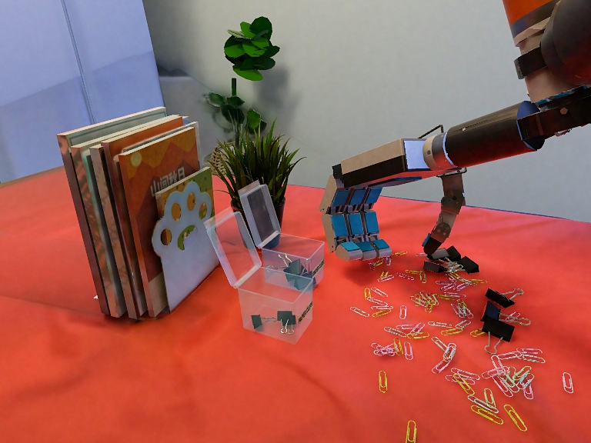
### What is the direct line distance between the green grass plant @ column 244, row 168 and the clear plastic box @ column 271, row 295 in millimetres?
215

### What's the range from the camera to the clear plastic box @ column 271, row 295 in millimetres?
498

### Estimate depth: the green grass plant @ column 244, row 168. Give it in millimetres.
608

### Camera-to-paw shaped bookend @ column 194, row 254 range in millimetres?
536

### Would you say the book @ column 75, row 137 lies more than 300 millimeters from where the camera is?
Yes

